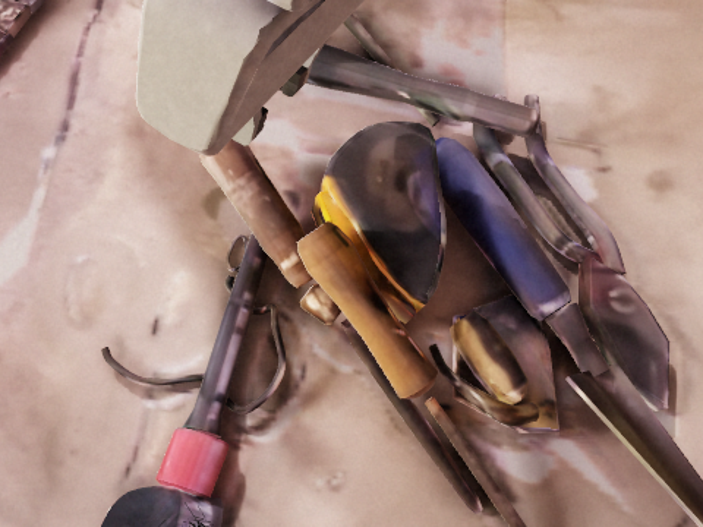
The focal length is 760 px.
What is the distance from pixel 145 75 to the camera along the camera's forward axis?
0.295 meters

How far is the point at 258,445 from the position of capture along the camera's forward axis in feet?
1.536

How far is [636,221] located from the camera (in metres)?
0.564

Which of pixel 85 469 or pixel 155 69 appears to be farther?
pixel 85 469

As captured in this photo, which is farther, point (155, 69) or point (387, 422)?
point (387, 422)

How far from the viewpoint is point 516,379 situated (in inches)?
18.60

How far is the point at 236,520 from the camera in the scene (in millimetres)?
453

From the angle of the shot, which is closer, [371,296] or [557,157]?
[371,296]

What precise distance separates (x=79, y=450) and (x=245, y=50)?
285mm

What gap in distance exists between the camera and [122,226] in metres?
0.495

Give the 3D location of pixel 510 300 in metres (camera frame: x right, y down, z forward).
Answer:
(0.109, 0.026, 0.516)

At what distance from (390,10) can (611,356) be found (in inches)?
12.02

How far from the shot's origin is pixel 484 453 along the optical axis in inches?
19.33

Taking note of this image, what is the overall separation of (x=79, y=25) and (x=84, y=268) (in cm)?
17.9

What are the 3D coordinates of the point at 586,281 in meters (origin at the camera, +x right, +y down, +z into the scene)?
(0.163, 0.013, 0.524)

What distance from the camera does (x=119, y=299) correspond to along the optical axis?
18.93 inches

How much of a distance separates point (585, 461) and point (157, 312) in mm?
297
